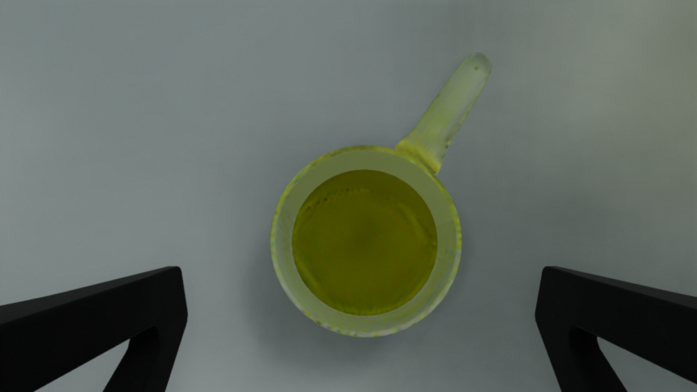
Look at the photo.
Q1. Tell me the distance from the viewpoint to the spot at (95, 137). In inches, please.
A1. 6.5

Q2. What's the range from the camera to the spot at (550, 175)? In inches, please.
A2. 6.3

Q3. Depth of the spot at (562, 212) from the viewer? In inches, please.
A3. 6.2

